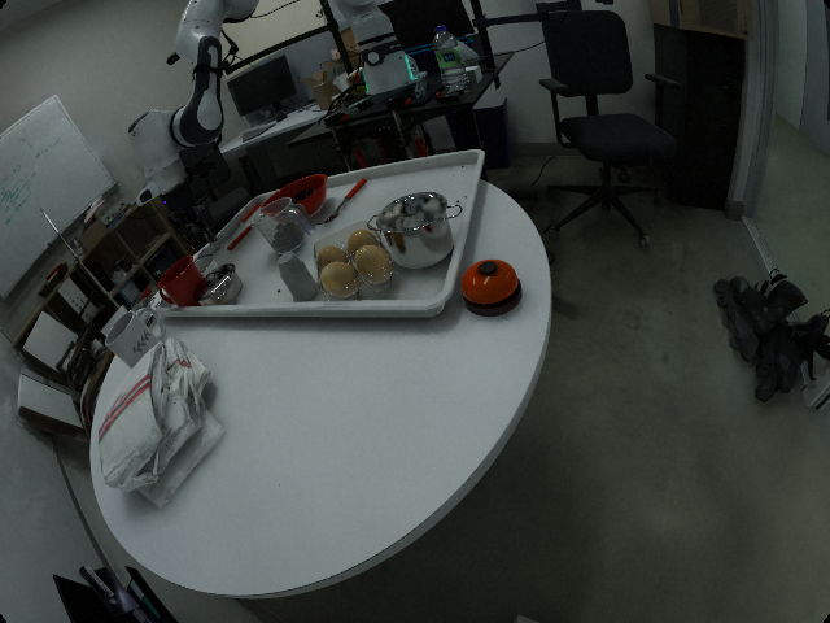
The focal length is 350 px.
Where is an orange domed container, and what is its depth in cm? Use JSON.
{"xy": [490, 283], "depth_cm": 37.1}
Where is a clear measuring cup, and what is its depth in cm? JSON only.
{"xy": [279, 234], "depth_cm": 58.7}
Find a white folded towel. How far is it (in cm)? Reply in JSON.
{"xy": [188, 423], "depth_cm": 34.7}
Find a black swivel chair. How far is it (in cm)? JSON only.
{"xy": [586, 39], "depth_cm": 117.9}
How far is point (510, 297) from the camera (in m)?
0.380
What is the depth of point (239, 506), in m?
0.298
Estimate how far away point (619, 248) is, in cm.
139.5
